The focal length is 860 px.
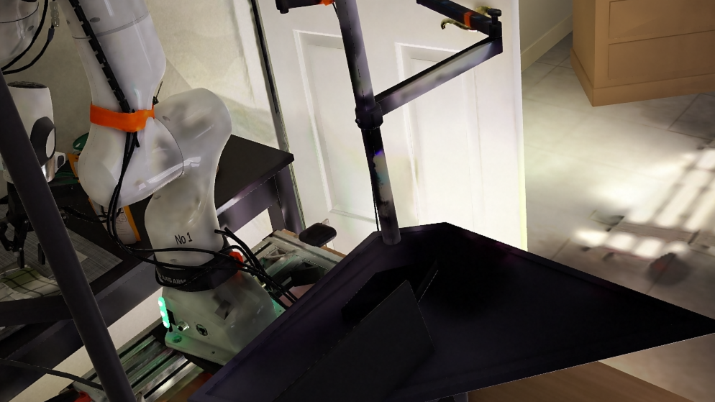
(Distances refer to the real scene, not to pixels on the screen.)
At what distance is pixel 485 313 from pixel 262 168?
0.821 metres

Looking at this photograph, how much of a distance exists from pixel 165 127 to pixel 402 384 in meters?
0.495

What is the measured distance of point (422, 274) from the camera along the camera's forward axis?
1.284m

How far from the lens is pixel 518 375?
1137 mm

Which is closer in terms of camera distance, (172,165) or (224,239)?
(172,165)

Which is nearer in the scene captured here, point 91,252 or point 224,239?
point 224,239

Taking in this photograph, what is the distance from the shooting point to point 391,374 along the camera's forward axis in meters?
1.131

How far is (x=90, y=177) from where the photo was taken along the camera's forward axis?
1194mm

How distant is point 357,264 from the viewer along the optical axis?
1.374 meters

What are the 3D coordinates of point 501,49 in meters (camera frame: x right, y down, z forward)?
(0.238, -0.250, 1.427)

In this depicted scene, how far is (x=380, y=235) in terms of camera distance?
1423mm

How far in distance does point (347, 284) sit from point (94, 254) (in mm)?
647

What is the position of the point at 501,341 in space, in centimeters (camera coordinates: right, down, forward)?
(19.7, 19.3, 118.4)

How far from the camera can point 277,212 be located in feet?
6.590

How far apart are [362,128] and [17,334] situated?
768mm

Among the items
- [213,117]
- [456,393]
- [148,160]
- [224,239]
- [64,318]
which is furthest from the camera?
[224,239]

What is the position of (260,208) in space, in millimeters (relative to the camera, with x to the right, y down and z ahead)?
(-218, 16, 1935)

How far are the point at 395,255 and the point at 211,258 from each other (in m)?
0.292

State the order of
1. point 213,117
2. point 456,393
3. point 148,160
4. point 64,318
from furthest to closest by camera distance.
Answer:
point 213,117, point 148,160, point 456,393, point 64,318

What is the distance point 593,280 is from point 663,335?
14.0cm

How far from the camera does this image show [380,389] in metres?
1.118

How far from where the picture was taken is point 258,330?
4.501ft

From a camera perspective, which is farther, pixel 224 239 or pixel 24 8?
pixel 224 239
